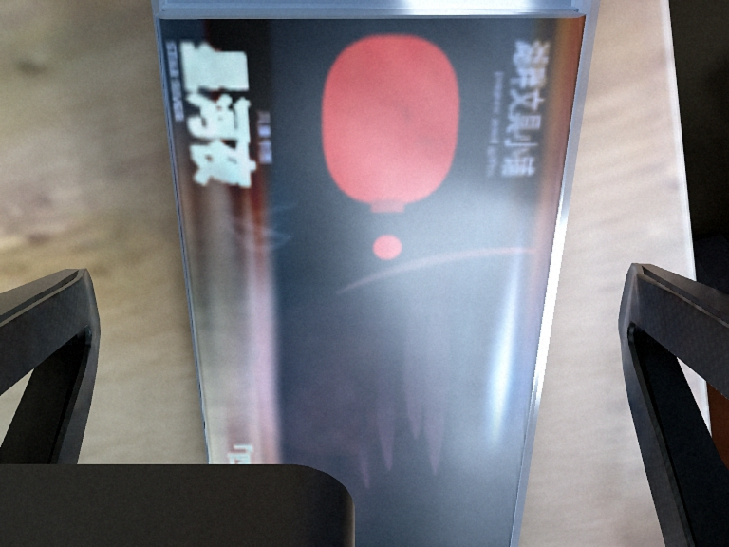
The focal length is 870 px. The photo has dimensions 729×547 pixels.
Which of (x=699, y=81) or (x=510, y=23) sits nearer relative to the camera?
(x=510, y=23)

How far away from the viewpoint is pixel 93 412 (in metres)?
0.24

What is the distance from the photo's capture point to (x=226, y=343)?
185 millimetres

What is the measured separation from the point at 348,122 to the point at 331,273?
0.03 metres

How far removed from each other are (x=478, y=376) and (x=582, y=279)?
4.3 cm

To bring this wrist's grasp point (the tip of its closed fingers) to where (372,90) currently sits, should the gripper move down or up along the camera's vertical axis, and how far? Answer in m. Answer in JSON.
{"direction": "up", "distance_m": 0.039}

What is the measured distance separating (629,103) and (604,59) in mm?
12

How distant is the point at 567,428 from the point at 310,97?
0.13 meters

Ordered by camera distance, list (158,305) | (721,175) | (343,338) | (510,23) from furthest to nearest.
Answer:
(721,175) > (158,305) > (343,338) > (510,23)

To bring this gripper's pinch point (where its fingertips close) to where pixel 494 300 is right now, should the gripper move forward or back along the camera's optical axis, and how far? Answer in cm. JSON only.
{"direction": "forward", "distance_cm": 2.3}

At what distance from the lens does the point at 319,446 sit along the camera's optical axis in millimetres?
202

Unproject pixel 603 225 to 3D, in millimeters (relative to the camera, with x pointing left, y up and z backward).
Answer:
(-57, 12, -208)

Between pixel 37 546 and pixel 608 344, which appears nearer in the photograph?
pixel 37 546

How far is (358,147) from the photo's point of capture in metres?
0.16

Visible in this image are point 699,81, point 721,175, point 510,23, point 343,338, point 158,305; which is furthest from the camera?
point 721,175

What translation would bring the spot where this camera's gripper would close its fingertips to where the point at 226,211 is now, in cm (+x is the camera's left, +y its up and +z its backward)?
(2.6, 1.8, -1.0)

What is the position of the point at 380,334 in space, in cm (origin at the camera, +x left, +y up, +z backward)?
(-0.3, -1.3, -18.5)

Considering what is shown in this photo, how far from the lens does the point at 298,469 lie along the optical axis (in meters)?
0.08

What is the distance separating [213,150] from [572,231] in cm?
9.3

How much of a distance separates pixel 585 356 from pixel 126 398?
0.404ft

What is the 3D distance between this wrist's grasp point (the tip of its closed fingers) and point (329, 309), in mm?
24

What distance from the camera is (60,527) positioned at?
2.81 inches

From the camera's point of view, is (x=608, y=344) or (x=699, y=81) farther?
(x=699, y=81)

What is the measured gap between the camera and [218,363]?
0.616 feet

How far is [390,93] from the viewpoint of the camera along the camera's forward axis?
0.514 ft

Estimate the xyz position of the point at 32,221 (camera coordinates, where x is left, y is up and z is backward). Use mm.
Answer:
(78, 12, -205)

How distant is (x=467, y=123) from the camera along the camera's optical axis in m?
0.16
